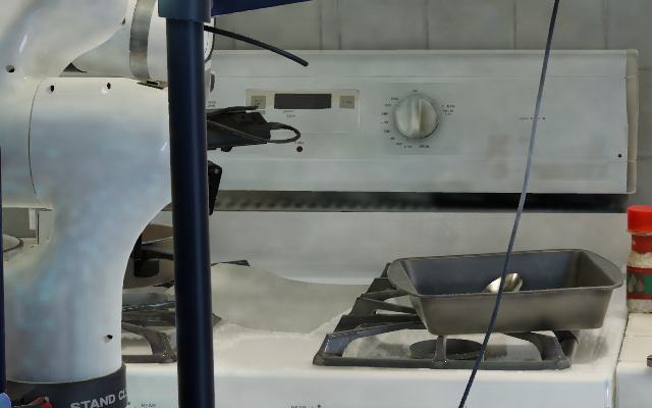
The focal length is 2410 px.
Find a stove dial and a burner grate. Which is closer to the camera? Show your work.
Stove dial: at (413, 117), depth: about 289.1 cm
Burner grate: at (330, 348), depth: about 247.9 cm
Compare the depths: 247.9 < 289.1
Answer: burner grate
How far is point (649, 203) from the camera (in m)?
2.999
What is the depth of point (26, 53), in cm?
200.6
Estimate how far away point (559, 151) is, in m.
2.880
